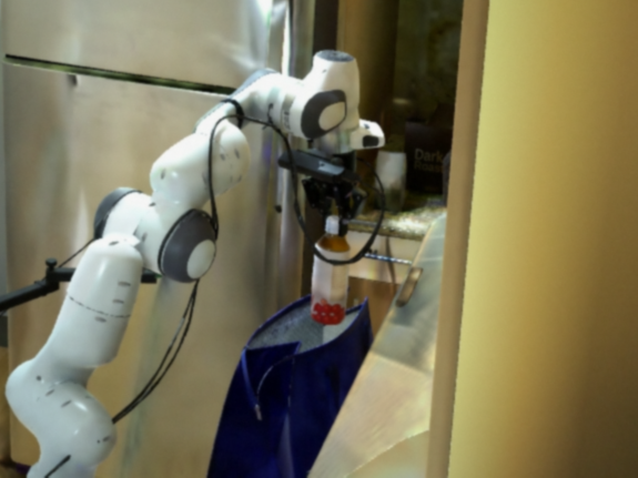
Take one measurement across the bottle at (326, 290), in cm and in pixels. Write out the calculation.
Physical size: about 6.6 cm
Edges: (312, 289), (347, 292)
Size in the image = sqrt((347 - 312)^2 + (292 - 289)^2) = 35 px
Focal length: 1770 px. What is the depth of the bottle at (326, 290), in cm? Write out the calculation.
Depth = focal length * physical size / size in the image = 1770 * 6.6 / 35 = 333.8 cm
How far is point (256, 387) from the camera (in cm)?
337.1
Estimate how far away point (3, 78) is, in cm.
427.0
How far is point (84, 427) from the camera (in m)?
2.766
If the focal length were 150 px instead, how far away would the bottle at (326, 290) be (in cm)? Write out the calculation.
Depth = focal length * physical size / size in the image = 150 * 6.6 / 35 = 28.3 cm
